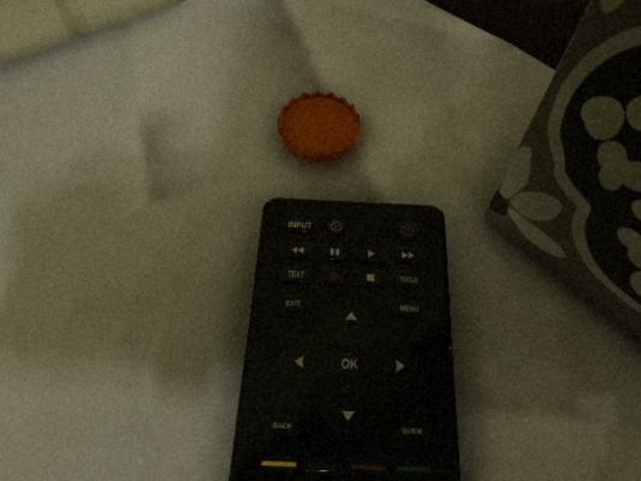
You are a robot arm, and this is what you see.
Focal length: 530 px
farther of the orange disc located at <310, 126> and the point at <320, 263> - the orange disc located at <310, 126>
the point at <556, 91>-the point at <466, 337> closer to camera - the point at <556, 91>
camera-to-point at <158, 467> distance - 15.2 cm
